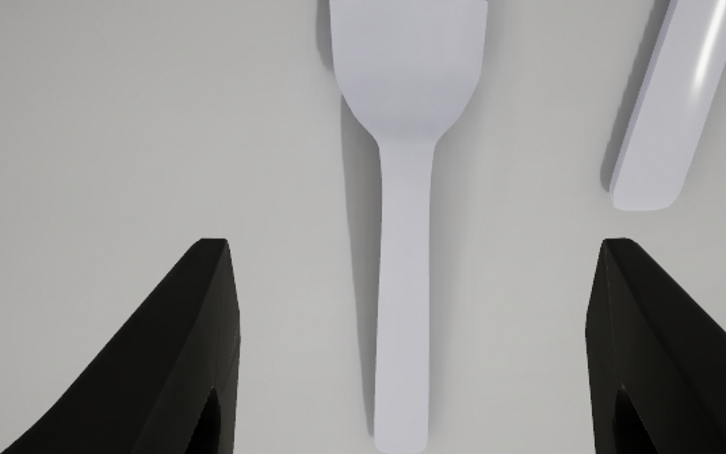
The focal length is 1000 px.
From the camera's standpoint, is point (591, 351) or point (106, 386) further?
point (591, 351)

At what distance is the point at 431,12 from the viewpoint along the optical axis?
14.9 cm

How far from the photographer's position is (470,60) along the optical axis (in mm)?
152

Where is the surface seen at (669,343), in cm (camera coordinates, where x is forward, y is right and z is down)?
(7.8, 2.4, 0.9)

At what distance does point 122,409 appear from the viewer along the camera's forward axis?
0.07 m

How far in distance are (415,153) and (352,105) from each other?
13 millimetres

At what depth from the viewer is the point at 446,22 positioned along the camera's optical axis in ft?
0.49

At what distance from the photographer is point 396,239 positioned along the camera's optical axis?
17.1 cm

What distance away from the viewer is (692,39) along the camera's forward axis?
0.15m

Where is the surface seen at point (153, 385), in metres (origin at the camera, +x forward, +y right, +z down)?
(0.074, -0.015, 0.012)

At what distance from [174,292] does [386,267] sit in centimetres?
9.2

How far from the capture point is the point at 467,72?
0.503 ft

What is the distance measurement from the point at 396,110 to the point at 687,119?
0.05m

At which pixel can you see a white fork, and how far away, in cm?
(392, 35), 15.1 cm

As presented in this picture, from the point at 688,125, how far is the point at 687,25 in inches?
0.78

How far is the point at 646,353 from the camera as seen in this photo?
83mm

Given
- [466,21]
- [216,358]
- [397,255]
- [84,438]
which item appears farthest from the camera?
[397,255]

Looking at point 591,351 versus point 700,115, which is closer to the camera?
point 591,351
